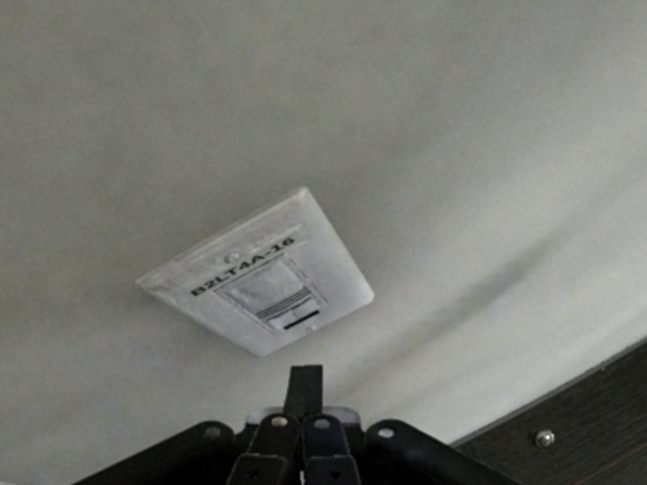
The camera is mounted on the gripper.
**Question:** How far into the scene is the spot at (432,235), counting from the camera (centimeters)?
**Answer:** I'd estimate 27 cm.

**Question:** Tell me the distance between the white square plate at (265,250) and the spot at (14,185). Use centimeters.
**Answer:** 10 cm or so.

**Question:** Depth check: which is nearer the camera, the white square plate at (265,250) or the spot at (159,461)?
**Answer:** The spot at (159,461) is nearer.

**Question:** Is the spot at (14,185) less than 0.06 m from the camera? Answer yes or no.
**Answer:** No

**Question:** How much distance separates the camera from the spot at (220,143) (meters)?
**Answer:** Maybe 0.16 m.

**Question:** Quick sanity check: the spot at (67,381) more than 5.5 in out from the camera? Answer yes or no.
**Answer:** Yes

